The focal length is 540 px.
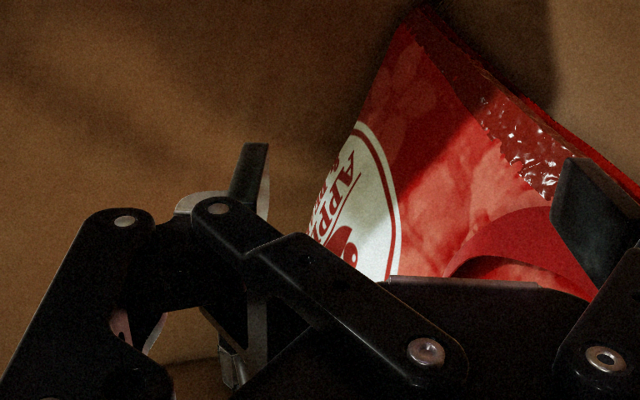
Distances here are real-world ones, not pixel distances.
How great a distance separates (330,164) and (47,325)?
1.087 ft

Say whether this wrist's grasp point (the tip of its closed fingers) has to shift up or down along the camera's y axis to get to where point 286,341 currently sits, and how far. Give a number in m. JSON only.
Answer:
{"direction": "down", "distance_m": 0.040}

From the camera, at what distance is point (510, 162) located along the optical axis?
224mm

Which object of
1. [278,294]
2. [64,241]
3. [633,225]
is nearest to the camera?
[278,294]

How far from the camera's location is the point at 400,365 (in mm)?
74

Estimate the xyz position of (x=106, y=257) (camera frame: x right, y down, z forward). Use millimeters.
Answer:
(-39, 11, 99)

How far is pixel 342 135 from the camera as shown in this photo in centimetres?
38.4

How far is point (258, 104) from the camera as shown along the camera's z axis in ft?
1.067

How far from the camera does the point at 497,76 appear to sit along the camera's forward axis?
0.841 feet

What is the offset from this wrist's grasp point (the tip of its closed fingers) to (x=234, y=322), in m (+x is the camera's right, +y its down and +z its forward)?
(-0.047, 0.039, -0.054)

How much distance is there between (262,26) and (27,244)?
208 millimetres

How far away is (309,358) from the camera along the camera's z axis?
0.082 m

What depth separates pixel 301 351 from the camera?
8.4cm

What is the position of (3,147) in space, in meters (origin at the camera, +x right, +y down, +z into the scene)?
(-0.162, -0.027, 0.279)

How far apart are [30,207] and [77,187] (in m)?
0.030

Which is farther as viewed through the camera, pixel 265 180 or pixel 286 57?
pixel 286 57

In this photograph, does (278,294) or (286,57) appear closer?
(278,294)

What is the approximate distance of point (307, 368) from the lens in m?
0.081

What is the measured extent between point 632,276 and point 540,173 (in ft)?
0.421

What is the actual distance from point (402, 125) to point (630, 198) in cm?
16.4

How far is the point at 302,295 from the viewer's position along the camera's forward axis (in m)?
0.087

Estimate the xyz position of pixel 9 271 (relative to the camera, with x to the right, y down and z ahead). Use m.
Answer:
(-0.207, 0.048, 0.363)

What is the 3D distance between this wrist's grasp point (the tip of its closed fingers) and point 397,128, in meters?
0.124

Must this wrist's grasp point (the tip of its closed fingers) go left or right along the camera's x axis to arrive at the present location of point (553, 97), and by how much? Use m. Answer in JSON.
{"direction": "right", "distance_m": 0.080}

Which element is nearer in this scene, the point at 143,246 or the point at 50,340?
the point at 50,340

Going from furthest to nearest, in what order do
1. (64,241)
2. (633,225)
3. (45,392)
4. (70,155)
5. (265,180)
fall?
(64,241), (70,155), (265,180), (633,225), (45,392)

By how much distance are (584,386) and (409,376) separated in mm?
24
